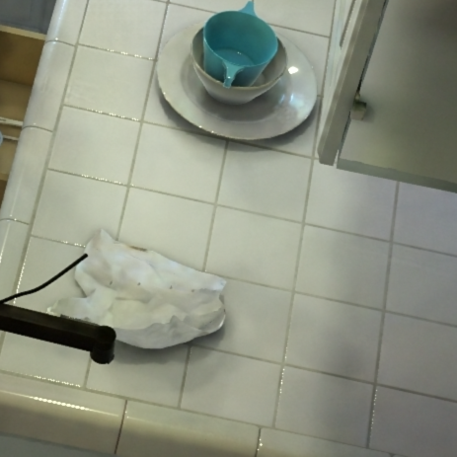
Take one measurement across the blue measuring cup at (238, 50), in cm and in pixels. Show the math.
True size ≈ 9.8 cm
Opposite edges: (213, 14), (257, 76)
Size in the image = √((257 - 213)² + (76 - 14)²) = 76 px
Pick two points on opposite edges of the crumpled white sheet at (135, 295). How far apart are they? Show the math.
True size ≈ 18.6 cm
Opposite edges: (75, 271), (218, 329)
Size in the image = √((218 - 75)² + (329 - 271)²) = 154 px
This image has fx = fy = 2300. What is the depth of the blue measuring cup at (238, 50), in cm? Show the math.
Depth = focal length · true size / size in the image = 2300 · 9.8 / 76 = 296.6 cm
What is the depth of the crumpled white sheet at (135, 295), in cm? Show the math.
Depth = focal length · true size / size in the image = 2300 · 18.6 / 154 = 277.8 cm
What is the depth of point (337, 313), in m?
2.768
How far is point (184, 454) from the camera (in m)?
2.636
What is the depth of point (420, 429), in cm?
267.1
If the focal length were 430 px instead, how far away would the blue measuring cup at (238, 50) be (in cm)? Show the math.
Depth = focal length · true size / size in the image = 430 · 9.8 / 76 = 55.4 cm
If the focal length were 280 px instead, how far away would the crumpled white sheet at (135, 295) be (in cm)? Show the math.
Depth = focal length · true size / size in the image = 280 · 18.6 / 154 = 33.8 cm
